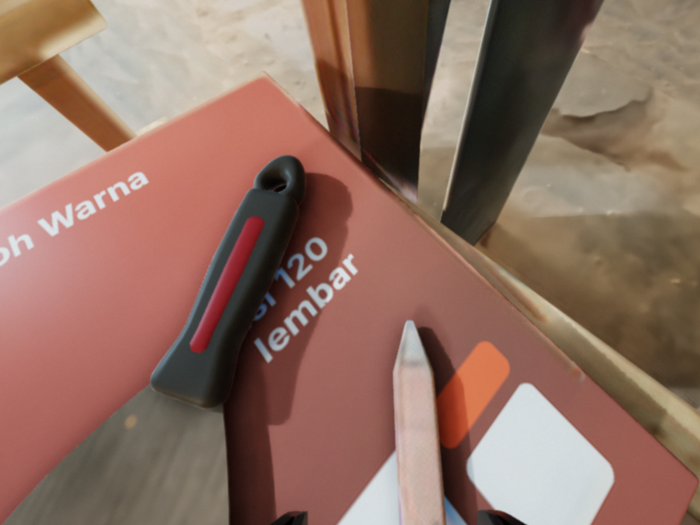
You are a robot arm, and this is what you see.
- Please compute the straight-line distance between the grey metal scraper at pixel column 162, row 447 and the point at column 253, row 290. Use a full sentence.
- Taking depth into account, the grey metal scraper at pixel column 162, row 447 and the point at column 253, row 290 are 6.9 centimetres apart.
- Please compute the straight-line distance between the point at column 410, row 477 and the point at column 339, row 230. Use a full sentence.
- Taking depth into account, the point at column 410, row 477 and the point at column 339, row 230 are 11.1 centimetres apart.
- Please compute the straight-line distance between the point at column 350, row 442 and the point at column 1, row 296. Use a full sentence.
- Taking depth into account, the point at column 350, row 442 and the point at column 1, row 296 are 18.8 centimetres apart.
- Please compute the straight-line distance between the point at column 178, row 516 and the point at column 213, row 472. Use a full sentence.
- Taking depth into account, the point at column 178, row 516 and the point at column 213, row 472 are 1.7 centimetres apart.
